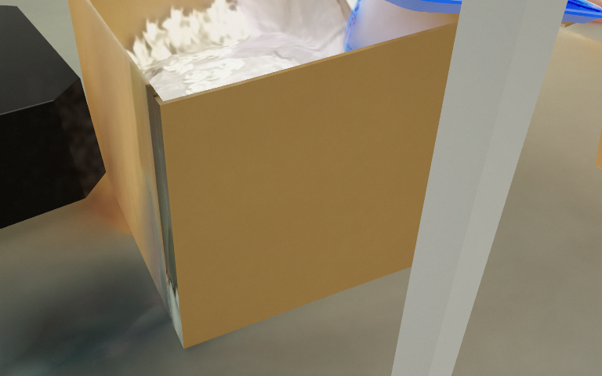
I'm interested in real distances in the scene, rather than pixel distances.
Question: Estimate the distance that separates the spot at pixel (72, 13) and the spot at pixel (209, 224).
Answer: Best guess: 54.4 centimeters.

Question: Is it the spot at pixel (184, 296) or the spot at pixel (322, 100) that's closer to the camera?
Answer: The spot at pixel (322, 100) is nearer the lens.

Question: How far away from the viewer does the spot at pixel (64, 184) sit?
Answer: Close to 95.1 centimeters.

